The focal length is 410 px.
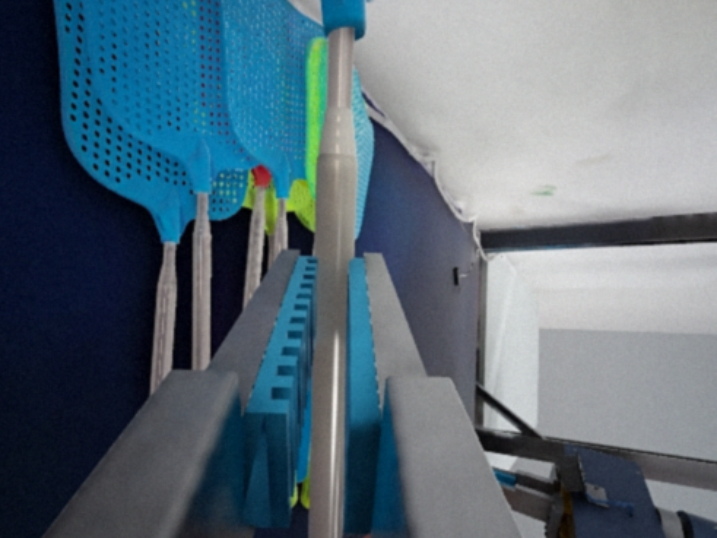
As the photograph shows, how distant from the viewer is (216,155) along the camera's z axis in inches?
8.16

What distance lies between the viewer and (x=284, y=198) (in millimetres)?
242

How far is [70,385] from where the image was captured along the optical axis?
158 mm

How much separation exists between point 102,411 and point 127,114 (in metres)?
0.12

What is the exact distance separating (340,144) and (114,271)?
5.61 inches

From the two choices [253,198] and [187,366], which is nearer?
[187,366]

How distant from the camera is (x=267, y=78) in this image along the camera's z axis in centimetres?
23.2

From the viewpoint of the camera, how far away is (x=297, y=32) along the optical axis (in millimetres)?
255

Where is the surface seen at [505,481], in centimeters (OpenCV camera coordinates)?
(15.4, 22.1, 41.4)

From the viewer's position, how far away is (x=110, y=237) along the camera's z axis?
6.90 inches

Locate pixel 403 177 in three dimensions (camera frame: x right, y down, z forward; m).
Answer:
(0.050, -0.099, 0.464)

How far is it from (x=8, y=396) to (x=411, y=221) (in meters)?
0.40

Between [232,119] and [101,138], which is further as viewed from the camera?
[232,119]

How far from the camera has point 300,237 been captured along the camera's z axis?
0.29 metres

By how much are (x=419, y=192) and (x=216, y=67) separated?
327 millimetres

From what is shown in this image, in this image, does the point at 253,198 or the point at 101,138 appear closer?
the point at 101,138

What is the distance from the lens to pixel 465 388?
0.69 m
